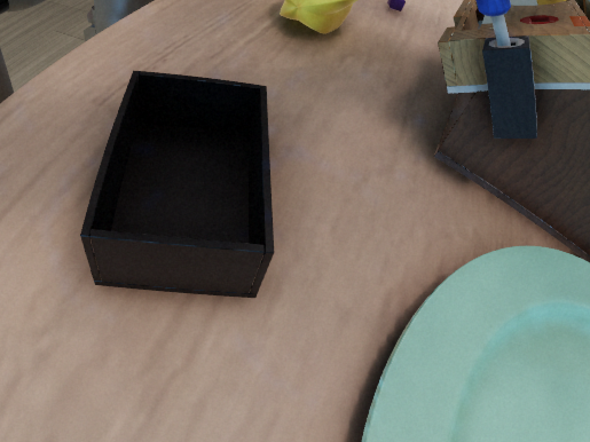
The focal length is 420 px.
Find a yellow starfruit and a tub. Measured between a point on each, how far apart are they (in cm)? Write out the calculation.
Yellow starfruit: at (325, 4), depth ≈ 24.7 cm
Tub: at (203, 206), depth ≈ 16.7 cm
Offset across the image ≈ 15.3 cm
Depth offset = 24.7 - 16.7 = 8.0 cm
Total distance = √(offset across the image² + depth offset²) = √(15.3² + 8.0²) = 17.3 cm
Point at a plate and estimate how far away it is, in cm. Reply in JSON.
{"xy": [501, 435], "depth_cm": 13.7}
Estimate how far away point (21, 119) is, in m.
0.17
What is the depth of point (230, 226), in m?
0.17
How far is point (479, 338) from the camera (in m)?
0.15
